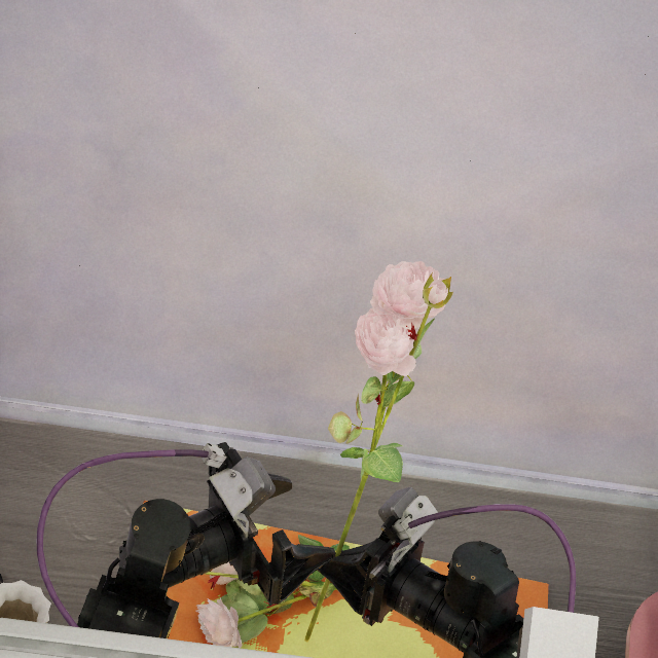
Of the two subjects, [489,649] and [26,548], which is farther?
[26,548]

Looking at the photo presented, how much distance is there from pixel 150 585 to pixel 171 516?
71 millimetres

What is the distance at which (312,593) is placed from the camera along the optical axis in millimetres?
2882

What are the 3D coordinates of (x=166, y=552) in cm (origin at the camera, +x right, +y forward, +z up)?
(-15.4, 224.0, -21.1)

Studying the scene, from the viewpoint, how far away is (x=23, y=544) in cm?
288.8

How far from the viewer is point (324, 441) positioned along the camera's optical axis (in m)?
3.108

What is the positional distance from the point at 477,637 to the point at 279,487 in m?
0.255

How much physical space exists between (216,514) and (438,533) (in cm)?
74.6

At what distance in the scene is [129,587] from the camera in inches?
90.10

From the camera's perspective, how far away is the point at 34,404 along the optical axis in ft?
9.997

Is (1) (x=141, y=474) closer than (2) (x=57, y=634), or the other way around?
(2) (x=57, y=634)

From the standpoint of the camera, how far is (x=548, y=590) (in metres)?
3.015

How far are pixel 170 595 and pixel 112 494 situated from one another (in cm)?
16.4

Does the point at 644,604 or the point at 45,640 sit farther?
the point at 644,604

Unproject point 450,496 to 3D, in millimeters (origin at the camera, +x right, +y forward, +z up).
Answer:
(158, 3081, -217)

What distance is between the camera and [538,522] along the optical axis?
3.083 m

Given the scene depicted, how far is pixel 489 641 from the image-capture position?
94.94 inches
